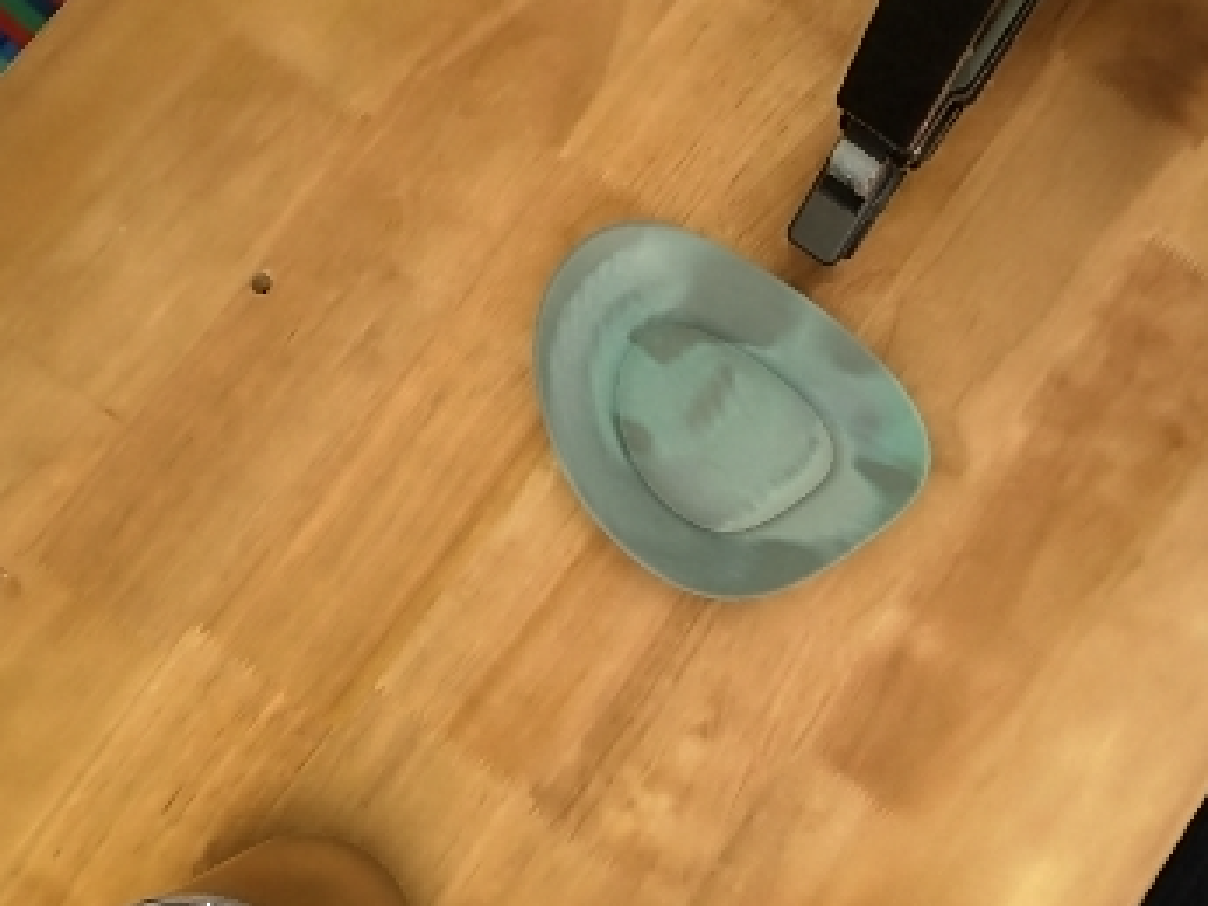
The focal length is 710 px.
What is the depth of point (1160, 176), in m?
0.313
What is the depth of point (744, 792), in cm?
28.4
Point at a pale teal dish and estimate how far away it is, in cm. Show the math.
Pixel: (761, 470)
Edge pixels: (560, 264), (850, 553)
Span in the image = sqrt((850 - 560)^2 + (553 - 264)^2) = 409 px
Physical span ≈ 16.2 cm
Depth = focal length * physical span / span in the image = 710 * 16.2 / 409 = 28.1 cm
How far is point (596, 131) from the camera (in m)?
0.313
